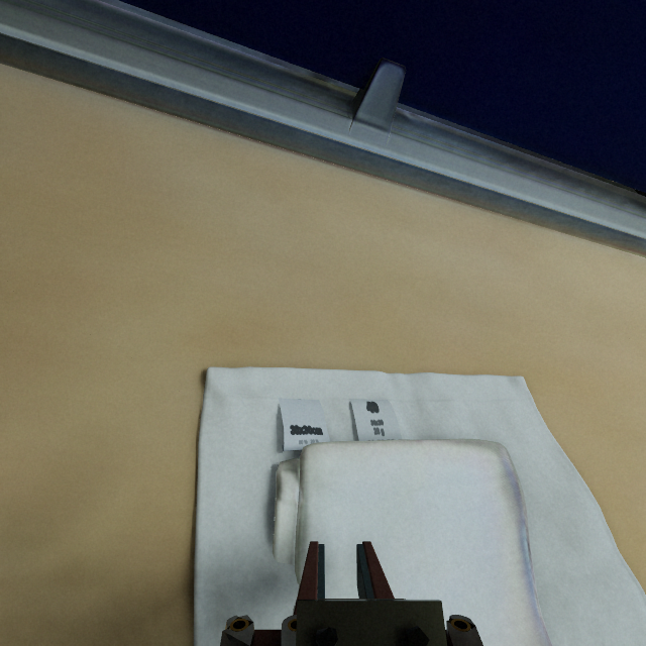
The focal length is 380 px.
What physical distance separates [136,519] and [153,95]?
0.481m

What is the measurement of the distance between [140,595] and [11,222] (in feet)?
0.926

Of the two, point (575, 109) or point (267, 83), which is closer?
point (267, 83)

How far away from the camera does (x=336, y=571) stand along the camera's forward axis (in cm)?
20.5

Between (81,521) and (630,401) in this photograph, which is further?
(630,401)

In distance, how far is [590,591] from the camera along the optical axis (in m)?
0.254

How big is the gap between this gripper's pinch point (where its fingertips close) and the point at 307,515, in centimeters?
3.7

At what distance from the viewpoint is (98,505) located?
20.3cm

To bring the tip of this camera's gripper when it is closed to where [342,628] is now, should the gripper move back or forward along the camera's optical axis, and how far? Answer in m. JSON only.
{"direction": "back", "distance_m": 0.117}

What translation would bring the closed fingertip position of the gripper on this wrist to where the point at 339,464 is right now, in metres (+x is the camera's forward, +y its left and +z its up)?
(0.054, -0.002, 0.029)

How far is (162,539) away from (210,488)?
3.4 centimetres

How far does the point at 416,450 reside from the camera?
262mm

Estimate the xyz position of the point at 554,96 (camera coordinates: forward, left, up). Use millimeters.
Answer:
(505, -305, 299)

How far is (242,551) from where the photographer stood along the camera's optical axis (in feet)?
0.677

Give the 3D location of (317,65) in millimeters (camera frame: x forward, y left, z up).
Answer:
(469, 7, 316)

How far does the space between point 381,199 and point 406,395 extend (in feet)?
0.977

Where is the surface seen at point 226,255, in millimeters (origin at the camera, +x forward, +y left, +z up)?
(350, 88, 61)

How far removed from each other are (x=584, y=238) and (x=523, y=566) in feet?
2.048

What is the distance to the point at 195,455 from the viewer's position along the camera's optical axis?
234 millimetres

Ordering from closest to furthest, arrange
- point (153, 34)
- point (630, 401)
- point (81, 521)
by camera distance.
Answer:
point (81, 521)
point (630, 401)
point (153, 34)

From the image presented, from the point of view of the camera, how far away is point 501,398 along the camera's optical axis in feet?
1.130

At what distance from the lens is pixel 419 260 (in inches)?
17.61

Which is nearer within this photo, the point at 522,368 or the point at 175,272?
the point at 175,272

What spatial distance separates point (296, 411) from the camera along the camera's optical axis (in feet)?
0.875

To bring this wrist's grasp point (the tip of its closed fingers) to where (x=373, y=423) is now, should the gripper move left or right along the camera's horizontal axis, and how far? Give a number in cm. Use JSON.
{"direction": "right", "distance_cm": 2.9}

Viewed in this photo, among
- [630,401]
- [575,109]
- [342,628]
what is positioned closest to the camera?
[342,628]

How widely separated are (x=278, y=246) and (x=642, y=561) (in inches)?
15.54
